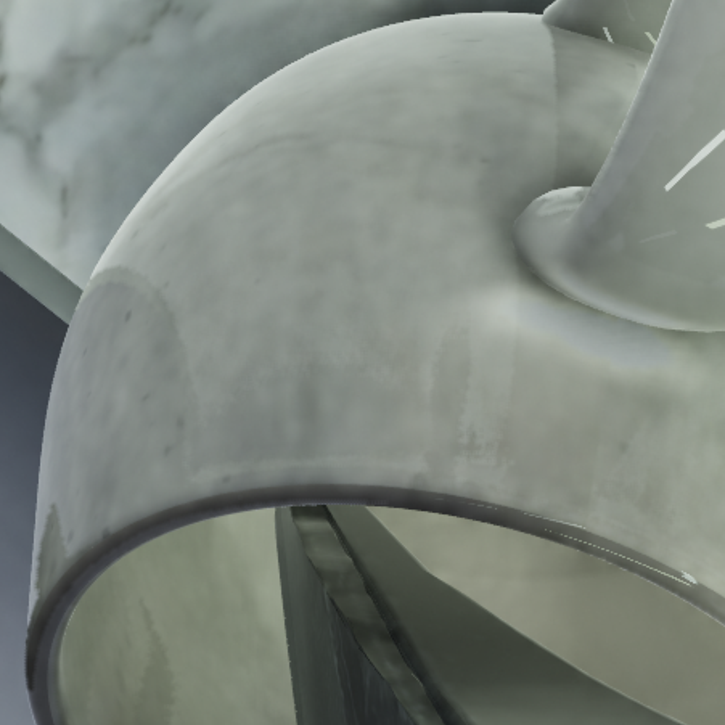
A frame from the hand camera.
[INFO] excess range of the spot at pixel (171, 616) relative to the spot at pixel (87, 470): 5.5 centimeters
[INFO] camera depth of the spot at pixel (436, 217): 10.5 centimeters
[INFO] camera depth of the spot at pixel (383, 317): 10.0 centimeters
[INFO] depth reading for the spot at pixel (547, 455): 9.3 centimeters
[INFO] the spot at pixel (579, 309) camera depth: 10.0 centimeters
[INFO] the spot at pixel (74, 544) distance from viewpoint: 10.4 centimeters
